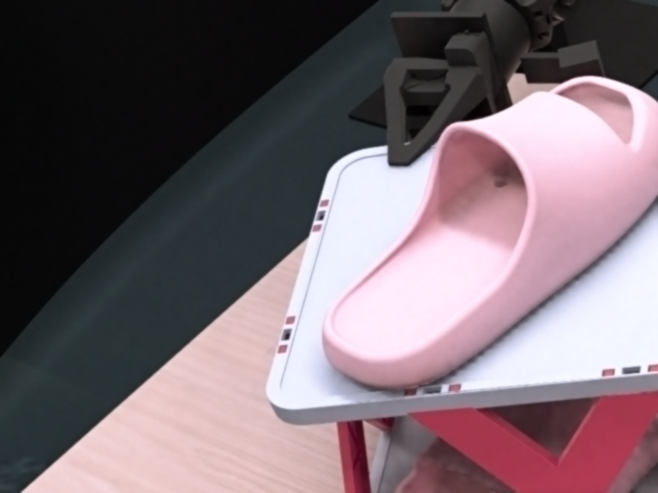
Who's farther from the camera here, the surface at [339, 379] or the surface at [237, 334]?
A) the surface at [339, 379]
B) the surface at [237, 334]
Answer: B) the surface at [237, 334]
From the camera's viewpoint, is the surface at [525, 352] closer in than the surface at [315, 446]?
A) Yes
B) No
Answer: A) Yes
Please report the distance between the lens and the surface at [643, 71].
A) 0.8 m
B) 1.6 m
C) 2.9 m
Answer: C) 2.9 m
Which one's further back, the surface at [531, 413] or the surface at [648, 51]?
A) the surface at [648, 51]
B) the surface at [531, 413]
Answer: A) the surface at [648, 51]
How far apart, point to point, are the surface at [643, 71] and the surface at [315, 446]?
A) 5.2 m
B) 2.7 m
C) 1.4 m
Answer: C) 1.4 m
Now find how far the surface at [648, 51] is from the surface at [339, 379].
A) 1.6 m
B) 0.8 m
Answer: A) 1.6 m
